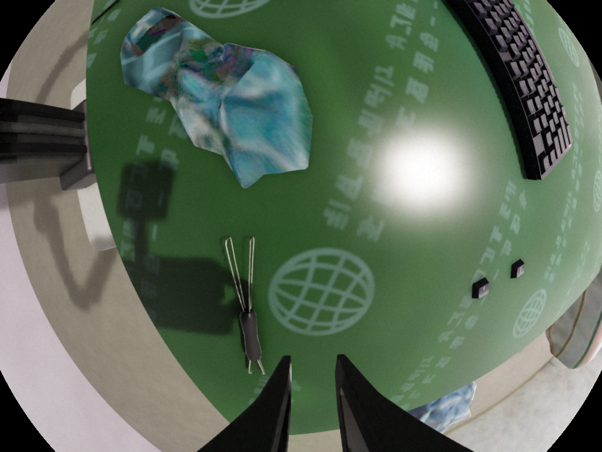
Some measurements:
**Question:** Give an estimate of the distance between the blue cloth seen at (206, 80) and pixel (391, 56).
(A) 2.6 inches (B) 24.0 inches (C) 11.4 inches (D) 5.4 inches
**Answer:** (D)

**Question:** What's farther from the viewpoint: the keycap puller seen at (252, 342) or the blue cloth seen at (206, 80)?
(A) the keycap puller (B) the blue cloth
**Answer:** (A)

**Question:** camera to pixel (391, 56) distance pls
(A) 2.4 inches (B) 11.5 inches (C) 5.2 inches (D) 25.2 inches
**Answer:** (C)

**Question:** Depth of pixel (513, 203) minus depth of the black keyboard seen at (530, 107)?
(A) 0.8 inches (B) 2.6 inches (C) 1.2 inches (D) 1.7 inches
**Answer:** (D)

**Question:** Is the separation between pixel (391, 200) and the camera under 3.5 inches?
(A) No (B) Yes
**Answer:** (A)

